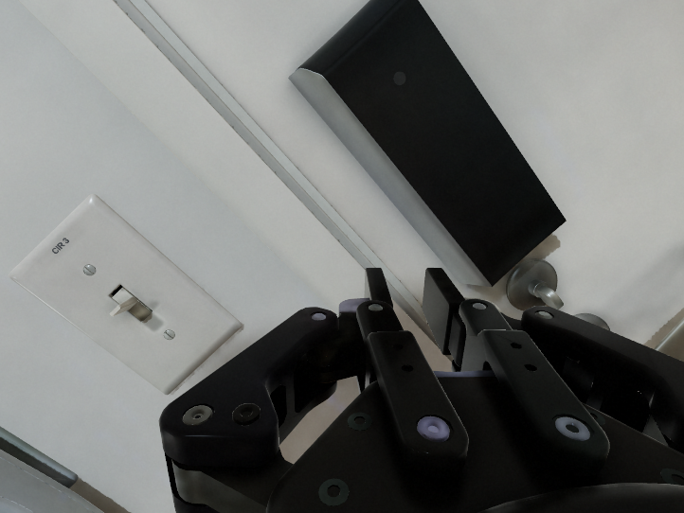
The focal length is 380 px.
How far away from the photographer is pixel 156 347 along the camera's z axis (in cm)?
24.0

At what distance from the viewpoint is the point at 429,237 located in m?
0.25

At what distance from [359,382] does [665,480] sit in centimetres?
7.6

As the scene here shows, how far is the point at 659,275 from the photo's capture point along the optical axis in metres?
0.30

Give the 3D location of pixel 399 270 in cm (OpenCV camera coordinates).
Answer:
(4.0, 1.0, 26.3)

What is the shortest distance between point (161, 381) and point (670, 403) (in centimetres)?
25.4

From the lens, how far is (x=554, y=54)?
0.25 meters

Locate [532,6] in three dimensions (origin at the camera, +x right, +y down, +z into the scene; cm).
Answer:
(11.8, -15.5, 23.8)

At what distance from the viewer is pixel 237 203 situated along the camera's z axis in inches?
8.78

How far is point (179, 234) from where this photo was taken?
231mm

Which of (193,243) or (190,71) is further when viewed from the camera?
(193,243)

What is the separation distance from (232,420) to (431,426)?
0.04 metres

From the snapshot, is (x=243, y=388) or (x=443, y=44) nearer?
(x=243, y=388)

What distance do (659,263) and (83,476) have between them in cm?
44.9

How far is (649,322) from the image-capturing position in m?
0.31

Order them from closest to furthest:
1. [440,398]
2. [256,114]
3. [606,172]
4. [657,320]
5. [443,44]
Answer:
[440,398]
[443,44]
[256,114]
[606,172]
[657,320]

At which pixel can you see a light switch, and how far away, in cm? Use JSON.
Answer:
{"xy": [95, 259], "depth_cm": 22.3}

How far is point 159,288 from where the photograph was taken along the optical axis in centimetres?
23.2
